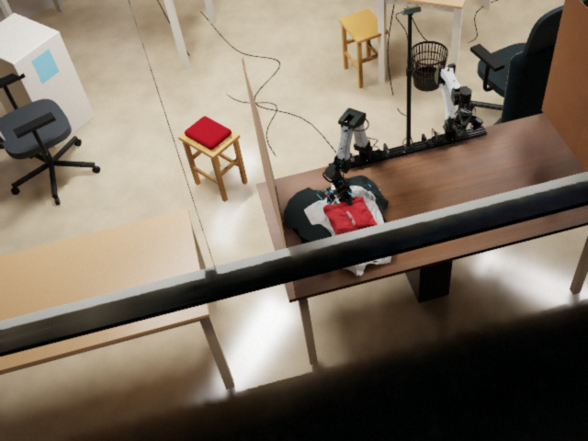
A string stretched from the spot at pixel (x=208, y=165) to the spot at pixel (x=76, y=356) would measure 164cm.
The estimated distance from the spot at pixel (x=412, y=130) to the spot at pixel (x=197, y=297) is 265cm.
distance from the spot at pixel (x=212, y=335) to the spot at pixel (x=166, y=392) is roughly 67cm
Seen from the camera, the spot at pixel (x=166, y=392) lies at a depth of 391cm.
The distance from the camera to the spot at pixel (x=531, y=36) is 403cm.
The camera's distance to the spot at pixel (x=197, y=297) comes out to 293cm.
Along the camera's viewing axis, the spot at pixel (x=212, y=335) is 346cm out.
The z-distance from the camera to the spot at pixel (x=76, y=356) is 412cm.
